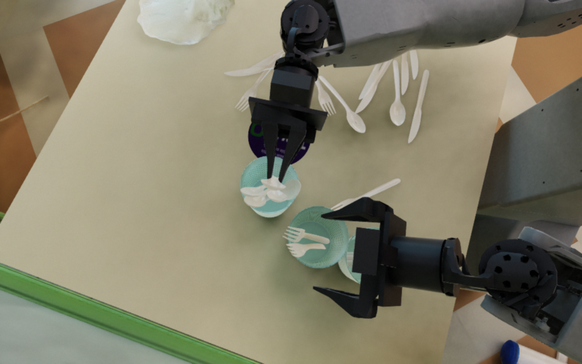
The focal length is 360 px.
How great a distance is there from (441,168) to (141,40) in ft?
2.117

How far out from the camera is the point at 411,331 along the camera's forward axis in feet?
2.055

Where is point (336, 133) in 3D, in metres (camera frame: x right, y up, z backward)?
(0.089, 0.094, -0.703)

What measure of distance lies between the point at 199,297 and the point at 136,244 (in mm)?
144

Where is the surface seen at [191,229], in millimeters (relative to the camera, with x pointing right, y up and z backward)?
(-177, -85, -645)

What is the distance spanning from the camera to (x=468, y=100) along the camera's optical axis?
736 millimetres

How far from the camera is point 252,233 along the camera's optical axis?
2.130 ft

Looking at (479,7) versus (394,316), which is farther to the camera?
(394,316)

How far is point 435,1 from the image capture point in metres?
0.493

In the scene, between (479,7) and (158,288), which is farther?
(158,288)

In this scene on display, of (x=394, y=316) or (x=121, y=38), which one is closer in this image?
(x=394, y=316)

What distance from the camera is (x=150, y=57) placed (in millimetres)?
717

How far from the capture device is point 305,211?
56.7 centimetres

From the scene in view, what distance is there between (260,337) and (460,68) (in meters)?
0.657

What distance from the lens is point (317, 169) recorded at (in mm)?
684

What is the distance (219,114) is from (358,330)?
468mm

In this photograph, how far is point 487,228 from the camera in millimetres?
1069
